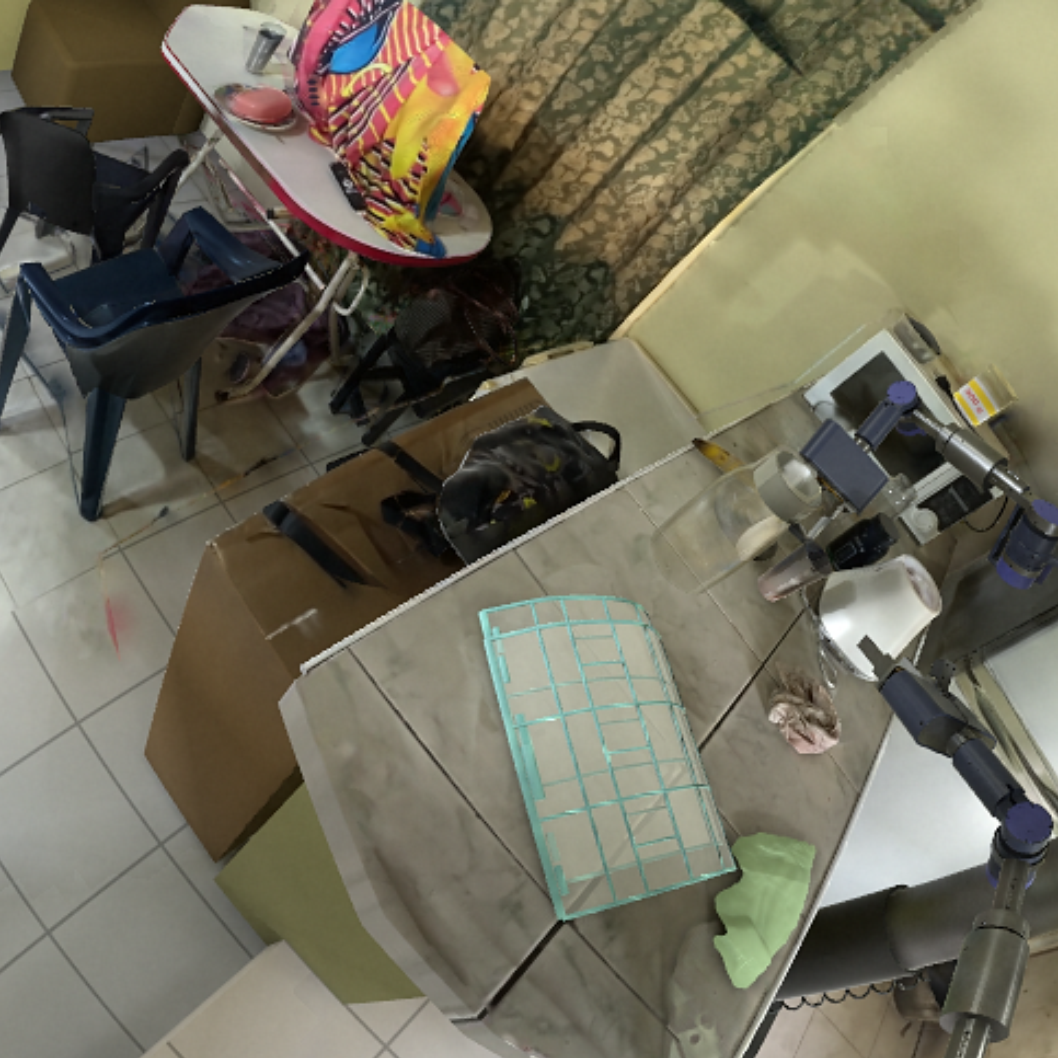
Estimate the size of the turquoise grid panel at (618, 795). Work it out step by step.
Physical size ≈ 30.1 cm
Edge pixels: (569, 622), (648, 898)
Size in pixels = √((648 − 569)² + (898 − 622)²) = 287 px
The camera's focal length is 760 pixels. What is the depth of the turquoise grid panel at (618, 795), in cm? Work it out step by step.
Distance from the camera = focal length × physical size ÷ size in pixels = 760 × 30.1 ÷ 287 = 79.7 cm
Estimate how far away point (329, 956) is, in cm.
131.0
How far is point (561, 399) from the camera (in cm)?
180.2
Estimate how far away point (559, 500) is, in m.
1.233
